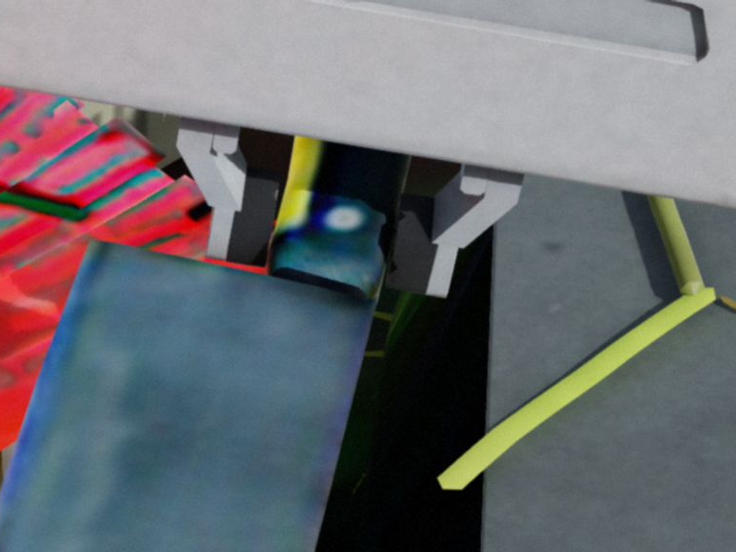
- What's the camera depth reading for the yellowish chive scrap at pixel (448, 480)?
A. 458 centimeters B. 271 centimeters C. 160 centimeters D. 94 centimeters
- D.
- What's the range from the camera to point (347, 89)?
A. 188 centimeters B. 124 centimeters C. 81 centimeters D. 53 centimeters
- C.
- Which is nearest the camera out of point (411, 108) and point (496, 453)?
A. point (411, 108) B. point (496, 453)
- A.
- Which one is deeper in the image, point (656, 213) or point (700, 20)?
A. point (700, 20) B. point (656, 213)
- B.
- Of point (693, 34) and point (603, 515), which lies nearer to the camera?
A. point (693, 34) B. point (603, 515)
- A.
